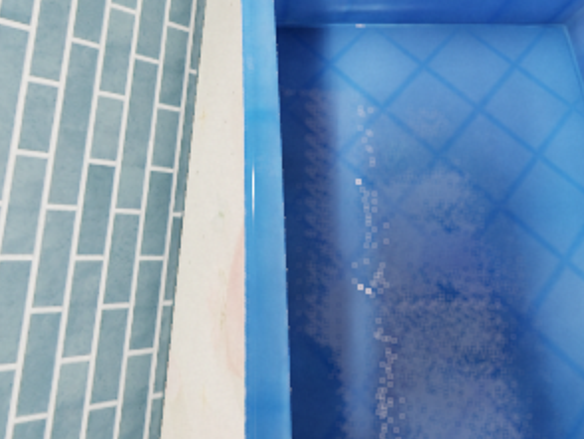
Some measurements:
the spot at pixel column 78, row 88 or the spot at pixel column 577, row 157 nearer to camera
The spot at pixel column 577, row 157
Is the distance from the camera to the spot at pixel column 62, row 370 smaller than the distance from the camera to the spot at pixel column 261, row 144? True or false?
False
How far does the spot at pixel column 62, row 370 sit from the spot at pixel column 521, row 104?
Around 56 cm
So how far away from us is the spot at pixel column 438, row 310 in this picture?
Around 13 cm
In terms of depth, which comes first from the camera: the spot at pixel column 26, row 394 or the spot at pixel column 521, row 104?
The spot at pixel column 521, row 104
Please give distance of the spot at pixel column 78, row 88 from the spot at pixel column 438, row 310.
Around 51 cm
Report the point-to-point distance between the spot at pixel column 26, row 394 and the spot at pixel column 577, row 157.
Around 58 cm
